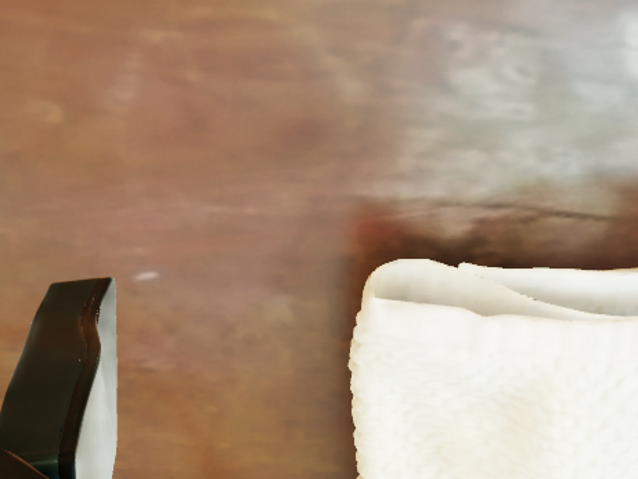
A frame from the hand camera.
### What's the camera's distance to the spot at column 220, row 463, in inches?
roughly 15.8 inches

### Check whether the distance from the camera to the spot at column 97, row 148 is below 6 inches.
nope

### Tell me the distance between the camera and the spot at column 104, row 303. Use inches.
roughly 5.9 inches

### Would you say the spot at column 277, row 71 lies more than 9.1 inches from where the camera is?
yep

